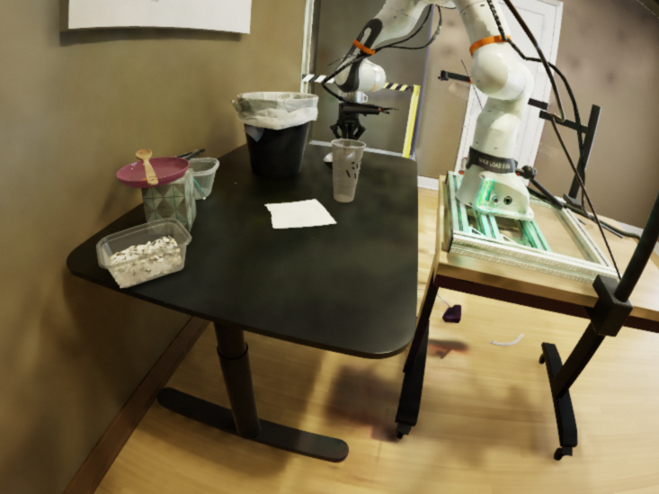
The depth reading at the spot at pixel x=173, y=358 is 1.238 m.
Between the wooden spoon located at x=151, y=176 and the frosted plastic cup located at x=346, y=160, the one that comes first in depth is the wooden spoon.
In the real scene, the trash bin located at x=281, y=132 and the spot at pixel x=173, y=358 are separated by 0.957 m, point to point.
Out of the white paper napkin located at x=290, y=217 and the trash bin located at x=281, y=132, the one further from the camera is the trash bin.
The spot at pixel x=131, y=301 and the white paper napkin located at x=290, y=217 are 0.597 m apart.
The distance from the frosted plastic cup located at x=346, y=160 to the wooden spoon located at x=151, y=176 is 0.509 m.
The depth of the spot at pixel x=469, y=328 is 1.576 m.
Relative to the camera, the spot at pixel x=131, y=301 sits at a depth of 0.977 m.
